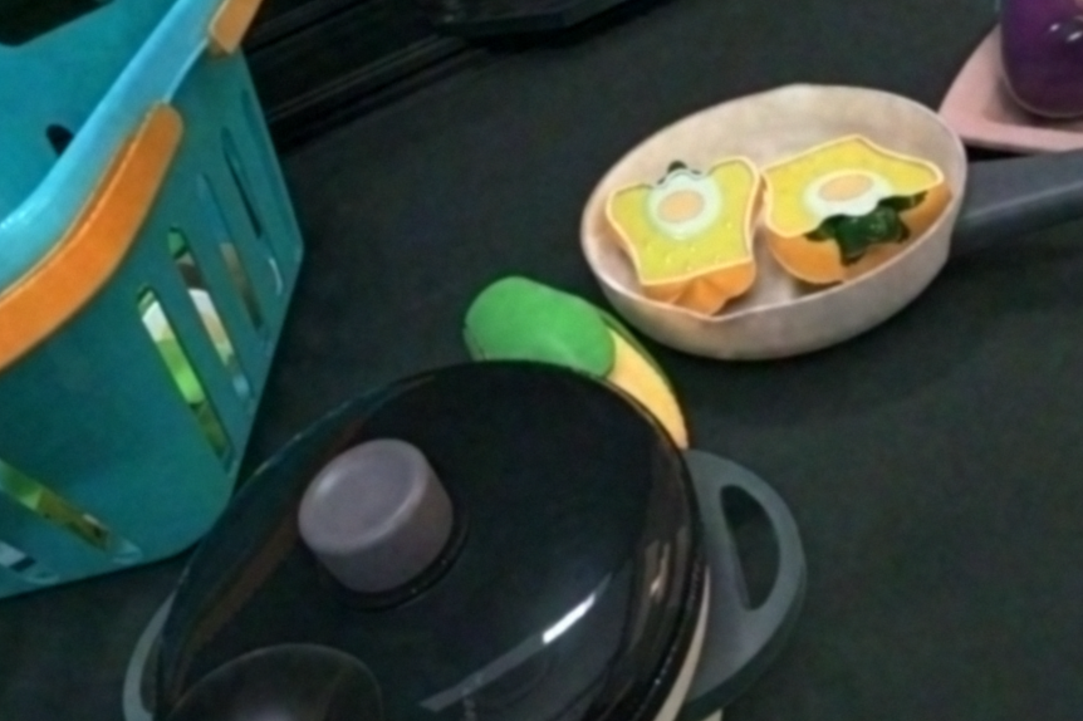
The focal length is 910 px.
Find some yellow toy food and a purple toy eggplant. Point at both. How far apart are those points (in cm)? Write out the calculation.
Yellow toy food: pixel (700, 236), depth: about 29.1 cm
Purple toy eggplant: pixel (1052, 11), depth: about 29.4 cm
Gap across the image: about 13.5 cm
Depth gap = 29.4 - 29.1 = 0.3 cm
Distance = sqrt(gap across the image^2 + depth gap^2) = sqrt(13.5^2 + 0.3^2) = 13.5 cm
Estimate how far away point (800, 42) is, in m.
0.418
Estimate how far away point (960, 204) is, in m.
0.258
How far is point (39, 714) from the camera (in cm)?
27.3
